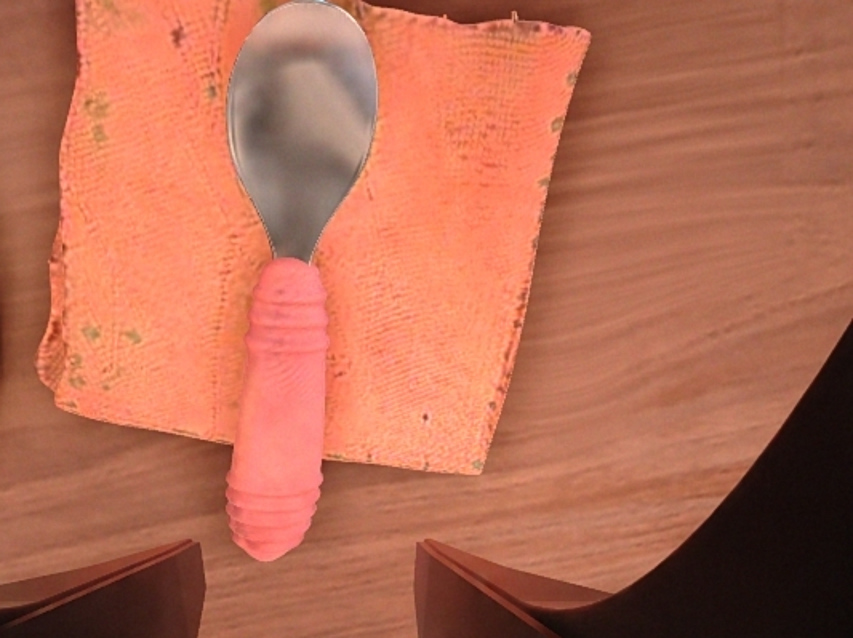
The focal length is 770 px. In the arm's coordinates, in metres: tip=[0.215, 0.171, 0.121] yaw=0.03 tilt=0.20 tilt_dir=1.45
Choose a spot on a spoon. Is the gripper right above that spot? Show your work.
Spoon: at (284, 130)
Going straight down, the gripper lands at: (311, 421)
Offset right in the image ~ -0.005 m
Offset up in the image ~ 0.063 m
Image right, in the arm's axes = (cos(yaw), sin(yaw)) = (cos(0.03), sin(0.03)) = (1.000, 0.030)
Image up, in the arm's axes = (-sin(yaw), cos(yaw)) = (-0.030, 1.000)
Move = offset right * image right + offset up * image up = -0.005 * (1.000, 0.030) + 0.063 * (-0.030, 1.000) = (-0.007, 0.063) m
New position = tip + move = (0.215, 0.171) + (-0.007, 0.063) = (0.208, 0.234) m
Distance to move = sqrt((-0.007)**2 + 0.063**2) = 0.063 m
Lined up (within 0.02 m)? 0.063 >= 0.02, so no
